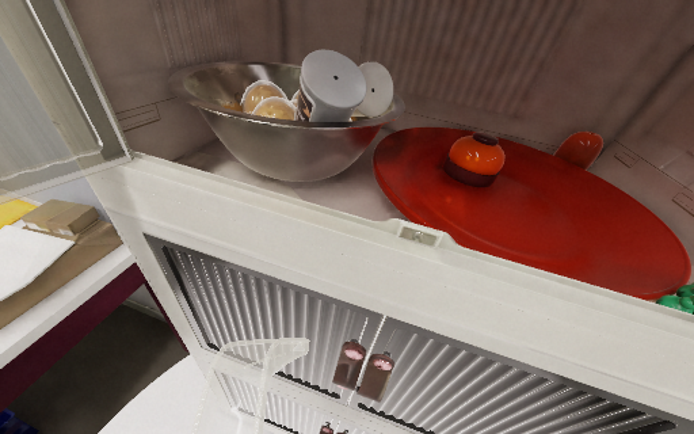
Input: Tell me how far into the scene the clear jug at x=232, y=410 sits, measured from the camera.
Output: 97 mm.
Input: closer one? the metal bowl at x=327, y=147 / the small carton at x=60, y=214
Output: The metal bowl.
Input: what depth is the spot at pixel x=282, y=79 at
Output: 293 mm.
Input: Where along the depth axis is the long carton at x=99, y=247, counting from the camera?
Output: 727 mm.
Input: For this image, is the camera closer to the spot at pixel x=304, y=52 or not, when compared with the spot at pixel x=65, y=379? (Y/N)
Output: Y.
